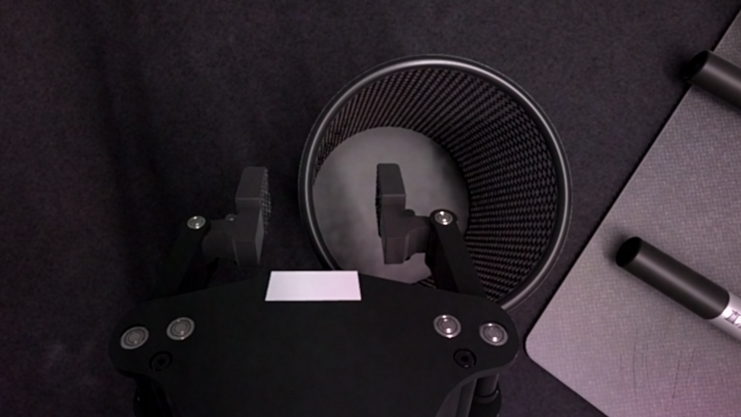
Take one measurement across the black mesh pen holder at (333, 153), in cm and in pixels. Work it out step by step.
Actual span ≈ 8.7 cm
Edge pixels: (305, 144), (571, 204)
Span in the image = sqrt((571 - 305)^2 + (204 - 144)^2) = 273 px
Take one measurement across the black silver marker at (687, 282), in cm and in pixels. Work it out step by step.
Actual span ≈ 1.7 cm
Edge pixels: (676, 302), (695, 270)
Span in the image = sqrt((695 - 676)^2 + (302 - 270)^2) = 37 px
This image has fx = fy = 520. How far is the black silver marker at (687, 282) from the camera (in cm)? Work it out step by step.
Depth = focal length * actual span / span in the image = 520 * 1.7 / 37 = 23.9 cm
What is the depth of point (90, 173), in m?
0.264
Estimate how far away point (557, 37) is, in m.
0.275
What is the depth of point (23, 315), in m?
0.255
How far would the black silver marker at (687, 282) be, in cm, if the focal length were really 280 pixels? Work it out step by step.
Depth = focal length * actual span / span in the image = 280 * 1.7 / 37 = 12.9 cm
